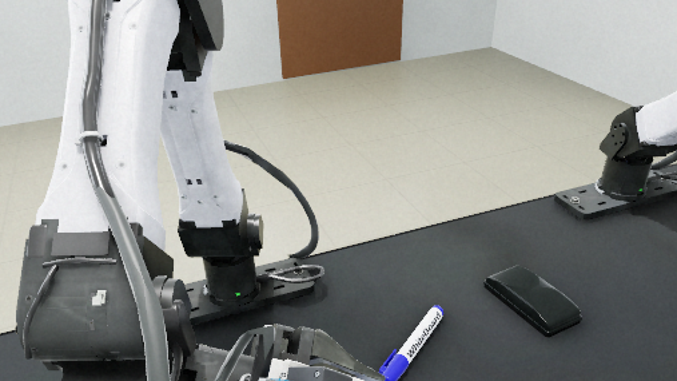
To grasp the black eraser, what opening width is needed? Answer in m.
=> Something like 0.056 meters.
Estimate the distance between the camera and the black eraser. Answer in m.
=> 0.660 meters or so.
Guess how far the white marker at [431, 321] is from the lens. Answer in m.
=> It's 0.660 meters away.
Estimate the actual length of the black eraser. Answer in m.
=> 0.107 meters or so.
